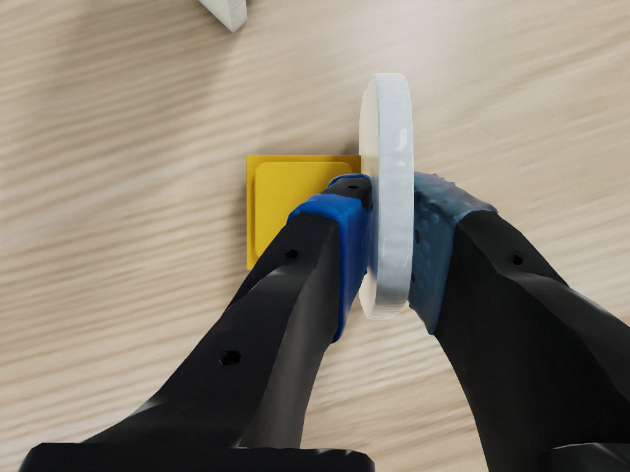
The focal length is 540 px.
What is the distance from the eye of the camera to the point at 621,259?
18.0 cm

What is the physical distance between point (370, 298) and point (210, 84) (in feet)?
0.319

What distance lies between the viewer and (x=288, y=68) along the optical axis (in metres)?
0.173

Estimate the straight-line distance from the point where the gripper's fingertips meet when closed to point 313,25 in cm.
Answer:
7.8

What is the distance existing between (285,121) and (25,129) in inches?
3.21

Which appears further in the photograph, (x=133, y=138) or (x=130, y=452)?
(x=133, y=138)

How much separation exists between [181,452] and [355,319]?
135mm

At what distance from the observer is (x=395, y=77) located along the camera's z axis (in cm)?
9.7

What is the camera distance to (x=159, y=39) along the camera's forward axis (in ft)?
0.561

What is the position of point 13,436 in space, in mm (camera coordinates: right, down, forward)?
(-95, 63, 171)

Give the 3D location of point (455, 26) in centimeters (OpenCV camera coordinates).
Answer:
(4.6, -6.8, 17.6)

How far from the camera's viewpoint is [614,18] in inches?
7.04

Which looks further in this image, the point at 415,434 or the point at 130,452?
the point at 415,434

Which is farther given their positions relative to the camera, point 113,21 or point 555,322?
point 113,21

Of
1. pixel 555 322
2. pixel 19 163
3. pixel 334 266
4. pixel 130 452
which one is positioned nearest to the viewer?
pixel 130 452

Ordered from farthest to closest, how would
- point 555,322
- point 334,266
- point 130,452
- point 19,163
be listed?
point 19,163 → point 334,266 → point 555,322 → point 130,452

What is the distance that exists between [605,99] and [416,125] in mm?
64

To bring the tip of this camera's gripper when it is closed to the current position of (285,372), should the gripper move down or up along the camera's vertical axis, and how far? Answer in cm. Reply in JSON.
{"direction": "down", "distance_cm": 2.9}

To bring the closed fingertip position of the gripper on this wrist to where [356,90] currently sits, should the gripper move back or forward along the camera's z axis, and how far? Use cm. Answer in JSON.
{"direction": "forward", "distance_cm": 5.3}

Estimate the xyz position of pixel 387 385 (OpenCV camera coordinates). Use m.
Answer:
(0.024, 0.049, 0.177)

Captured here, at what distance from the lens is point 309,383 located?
9.5 centimetres

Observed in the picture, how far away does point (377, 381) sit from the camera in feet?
0.579

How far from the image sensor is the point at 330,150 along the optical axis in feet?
0.573

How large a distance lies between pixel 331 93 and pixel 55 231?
98 mm

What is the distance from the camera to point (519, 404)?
0.247 ft

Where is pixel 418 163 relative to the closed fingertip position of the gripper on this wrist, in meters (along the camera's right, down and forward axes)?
(0.019, -0.012, 0.055)
